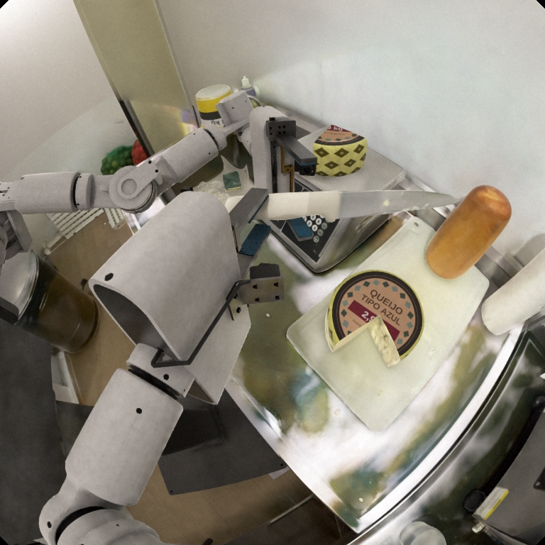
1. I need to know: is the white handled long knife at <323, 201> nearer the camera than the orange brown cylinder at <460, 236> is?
yes
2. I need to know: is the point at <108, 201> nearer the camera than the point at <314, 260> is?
yes
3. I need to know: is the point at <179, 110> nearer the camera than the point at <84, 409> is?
no
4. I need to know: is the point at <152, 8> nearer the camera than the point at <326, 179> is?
no
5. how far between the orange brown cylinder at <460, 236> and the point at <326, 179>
32.9 centimeters
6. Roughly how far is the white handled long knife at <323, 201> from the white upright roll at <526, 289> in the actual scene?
48.6 centimeters
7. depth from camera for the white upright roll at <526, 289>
35.6 centimeters
